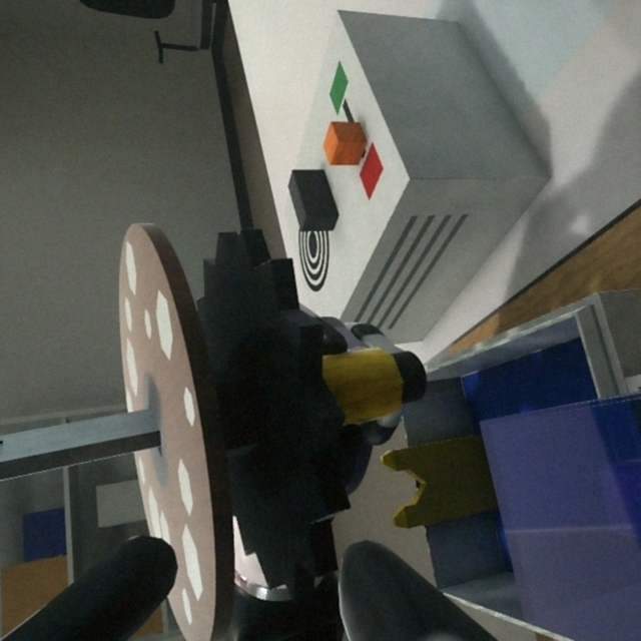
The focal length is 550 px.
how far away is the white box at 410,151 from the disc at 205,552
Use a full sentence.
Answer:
Measured point to point, the disc at 205,552 and the white box at 410,151 are 21.2 cm apart.
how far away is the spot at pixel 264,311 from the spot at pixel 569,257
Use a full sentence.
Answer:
Measured point to point, the spot at pixel 569,257 and the spot at pixel 264,311 are 20.4 cm apart.
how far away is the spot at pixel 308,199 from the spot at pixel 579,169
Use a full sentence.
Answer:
Measured point to point, the spot at pixel 579,169 and the spot at pixel 308,199 are 15.3 cm apart.
